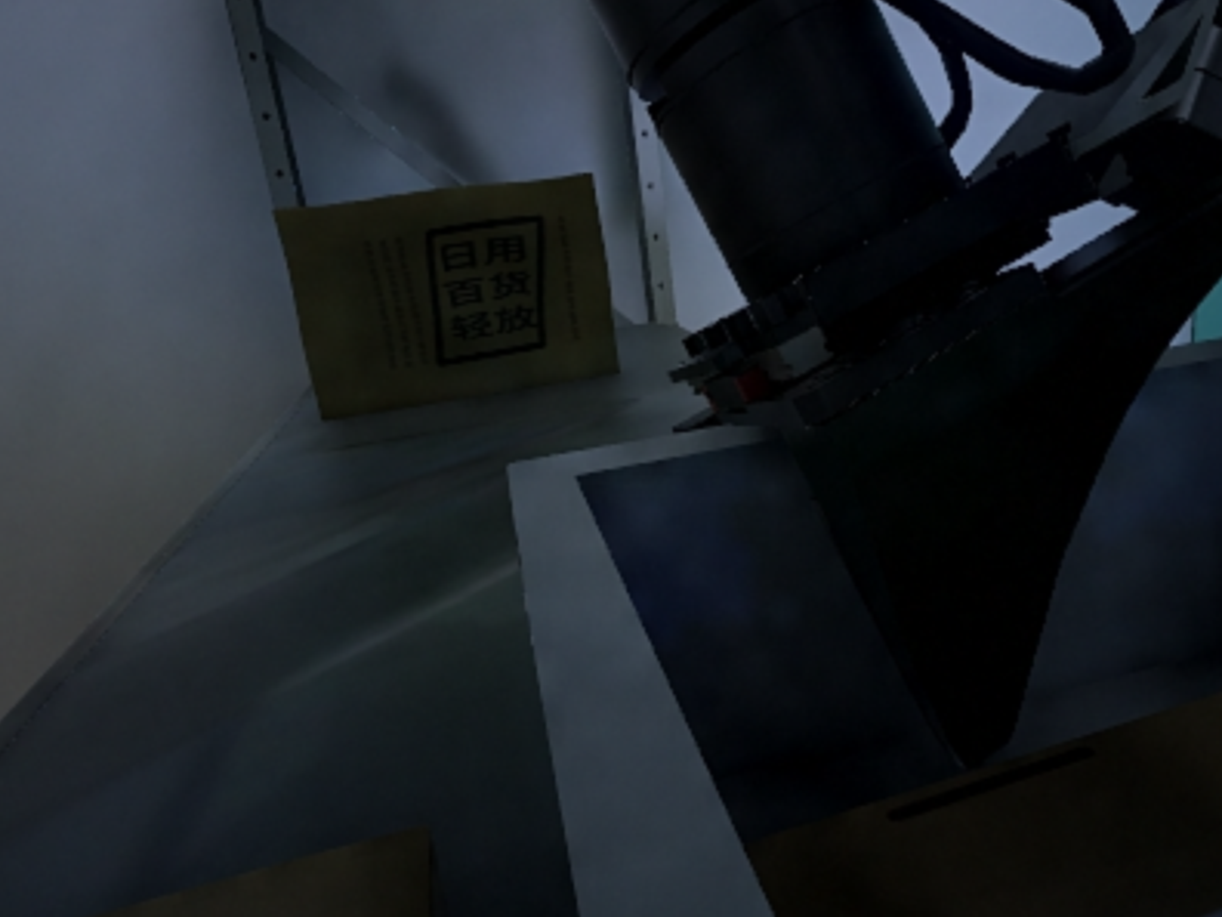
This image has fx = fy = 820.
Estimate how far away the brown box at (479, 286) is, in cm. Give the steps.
Physical size ~ 24.5 cm
Opposite edges: (296, 316), (607, 266)
Size in the image = sqrt((607 - 296)**2 + (316 - 266)**2) = 315 px
Distance = focal length * physical size / size in the image = 820 * 24.5 / 315 = 63.8 cm
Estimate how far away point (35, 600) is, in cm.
93.2
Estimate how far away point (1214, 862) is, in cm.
12.2
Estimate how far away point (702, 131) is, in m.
0.180
